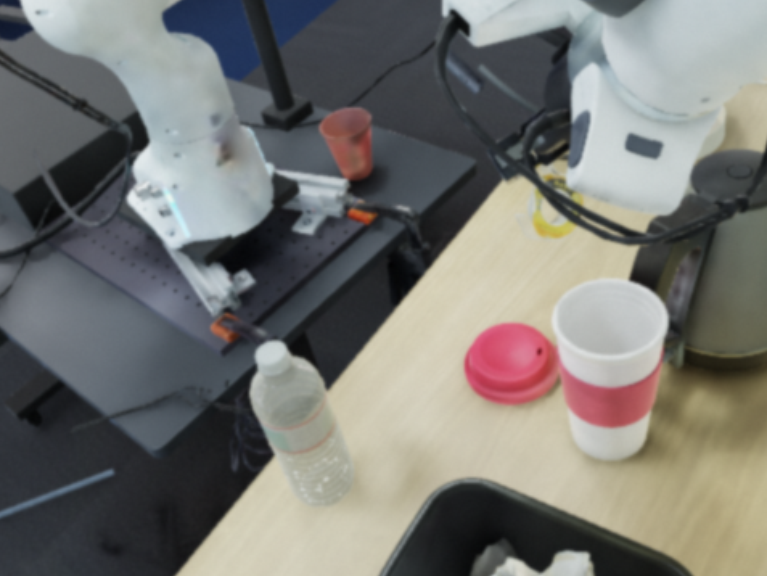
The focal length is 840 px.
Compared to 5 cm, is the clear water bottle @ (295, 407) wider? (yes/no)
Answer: yes
